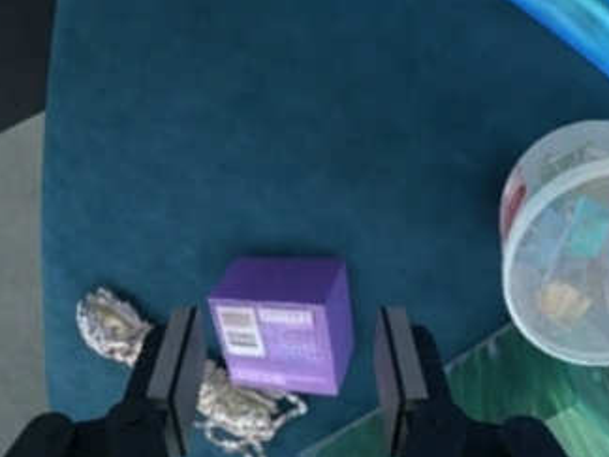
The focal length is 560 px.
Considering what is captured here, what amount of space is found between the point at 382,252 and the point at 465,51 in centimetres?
12.2

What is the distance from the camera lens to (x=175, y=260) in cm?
36.5

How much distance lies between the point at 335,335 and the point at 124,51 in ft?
0.661

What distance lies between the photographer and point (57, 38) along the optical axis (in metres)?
0.314

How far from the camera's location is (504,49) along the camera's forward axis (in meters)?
0.246

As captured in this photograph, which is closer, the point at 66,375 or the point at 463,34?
the point at 463,34

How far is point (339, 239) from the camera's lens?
322mm

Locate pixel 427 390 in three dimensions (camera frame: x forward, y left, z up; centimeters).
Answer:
(12.8, -2.9, -3.8)

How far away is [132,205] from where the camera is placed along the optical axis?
35.4 centimetres

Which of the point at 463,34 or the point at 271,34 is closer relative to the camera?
the point at 463,34

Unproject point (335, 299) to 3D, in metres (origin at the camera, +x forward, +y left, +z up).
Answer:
(0.306, -0.017, -0.039)

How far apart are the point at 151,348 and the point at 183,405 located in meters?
0.019

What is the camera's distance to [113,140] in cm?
33.4

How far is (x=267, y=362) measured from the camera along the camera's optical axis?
31.7 centimetres

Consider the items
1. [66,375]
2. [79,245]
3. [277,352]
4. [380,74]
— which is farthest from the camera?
[66,375]

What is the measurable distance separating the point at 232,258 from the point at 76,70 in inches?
6.04

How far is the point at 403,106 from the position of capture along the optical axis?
10.80 inches
